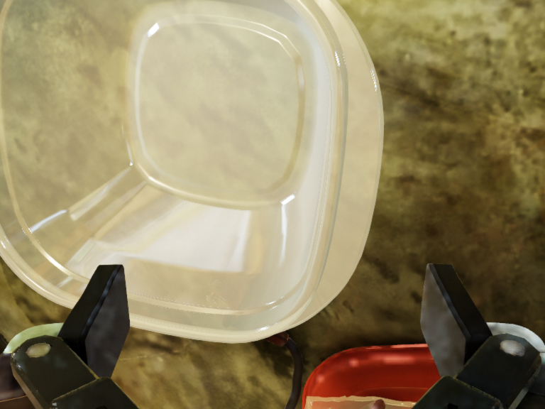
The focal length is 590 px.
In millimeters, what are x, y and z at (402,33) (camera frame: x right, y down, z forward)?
(59, -77, 268)

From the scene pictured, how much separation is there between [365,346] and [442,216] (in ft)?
0.29

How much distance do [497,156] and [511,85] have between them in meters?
0.03

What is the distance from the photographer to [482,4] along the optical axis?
256 millimetres

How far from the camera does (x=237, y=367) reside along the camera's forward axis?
36.6 centimetres

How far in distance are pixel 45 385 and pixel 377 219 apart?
21.7 cm

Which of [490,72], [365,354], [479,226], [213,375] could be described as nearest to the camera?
[490,72]

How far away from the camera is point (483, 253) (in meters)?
0.30

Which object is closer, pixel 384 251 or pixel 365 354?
pixel 384 251

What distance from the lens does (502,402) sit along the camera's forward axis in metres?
0.11

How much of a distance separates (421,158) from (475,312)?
0.15m

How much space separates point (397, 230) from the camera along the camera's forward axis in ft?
1.00

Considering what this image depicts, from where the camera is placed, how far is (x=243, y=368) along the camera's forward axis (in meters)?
0.36

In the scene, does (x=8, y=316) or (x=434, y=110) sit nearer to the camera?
(x=434, y=110)

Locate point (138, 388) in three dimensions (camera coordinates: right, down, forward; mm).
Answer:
(-89, 122, 394)

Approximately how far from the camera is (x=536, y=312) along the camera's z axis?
0.30 metres

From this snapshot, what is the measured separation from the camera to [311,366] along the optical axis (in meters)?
0.35

